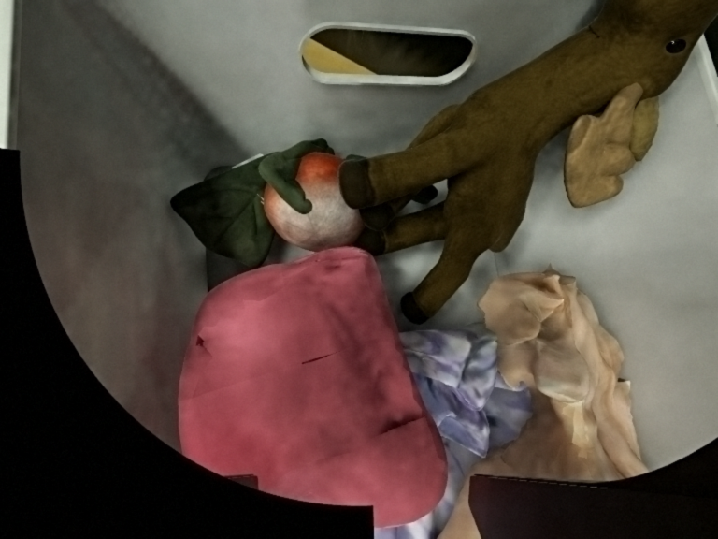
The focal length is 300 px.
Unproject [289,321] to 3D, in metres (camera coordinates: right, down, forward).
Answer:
(-0.034, 0.026, 0.150)

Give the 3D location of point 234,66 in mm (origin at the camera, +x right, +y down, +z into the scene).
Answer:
(-68, -110, 165)

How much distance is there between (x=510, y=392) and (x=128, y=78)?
0.985ft

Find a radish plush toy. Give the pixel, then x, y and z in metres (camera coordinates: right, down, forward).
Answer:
[232, 218], at (-0.082, -0.033, 0.198)

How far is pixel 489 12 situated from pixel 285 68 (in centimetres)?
11.0

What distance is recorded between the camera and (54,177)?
10.1 centimetres

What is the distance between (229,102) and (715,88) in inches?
10.05

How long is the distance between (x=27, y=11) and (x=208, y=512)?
0.523 ft

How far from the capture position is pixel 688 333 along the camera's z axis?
0.16 meters

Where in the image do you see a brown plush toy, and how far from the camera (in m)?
(639, 35), 0.135 m

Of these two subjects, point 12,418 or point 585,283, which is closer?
point 12,418

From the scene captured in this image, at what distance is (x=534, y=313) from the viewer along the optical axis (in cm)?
19.3

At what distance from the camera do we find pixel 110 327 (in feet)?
0.40

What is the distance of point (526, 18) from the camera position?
0.16 meters

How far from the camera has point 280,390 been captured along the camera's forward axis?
142 millimetres

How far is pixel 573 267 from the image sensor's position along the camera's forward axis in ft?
0.73

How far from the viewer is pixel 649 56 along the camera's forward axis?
140 millimetres

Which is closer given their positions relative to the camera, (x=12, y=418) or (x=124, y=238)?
(x=12, y=418)

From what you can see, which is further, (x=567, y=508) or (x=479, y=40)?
(x=479, y=40)
